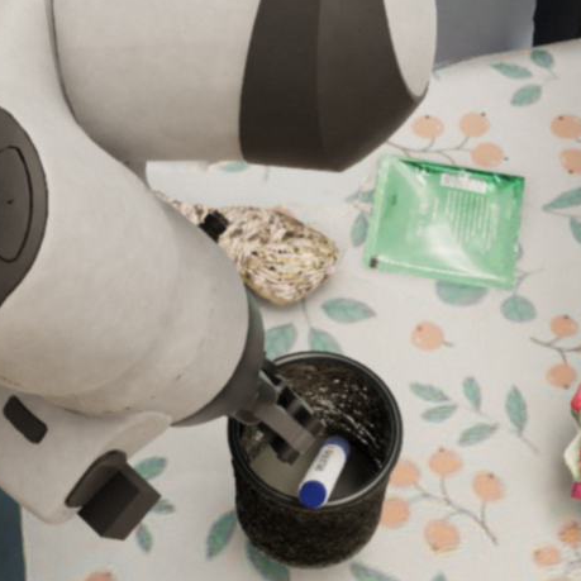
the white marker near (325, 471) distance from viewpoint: 71 centimeters
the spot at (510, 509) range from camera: 86 centimeters
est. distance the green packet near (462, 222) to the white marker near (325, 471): 30 centimeters
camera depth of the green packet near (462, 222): 95 centimeters
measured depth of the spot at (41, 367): 46 centimeters
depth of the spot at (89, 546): 84 centimeters
